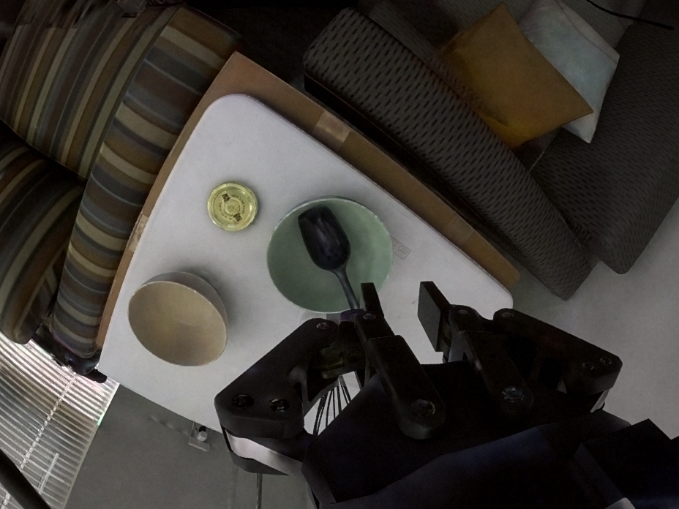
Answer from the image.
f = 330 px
- I'd like the distance from the camera to the beige bowl at pixel [183, 322]. In cm, please. Leave out the unit.
= 46.8
- Estimate depth: the black spoon at pixel [316, 234]. In cm, please. Leave out the unit.
= 41.7
- What's farther from the viewpoint: the spot at pixel [329, 445] or the spot at pixel [670, 305]?
= spot at pixel [670, 305]
- How far does the round yellow disc at pixel [238, 205] lie from the point of view of this shot, in cm? Leave out the unit.
= 39.7
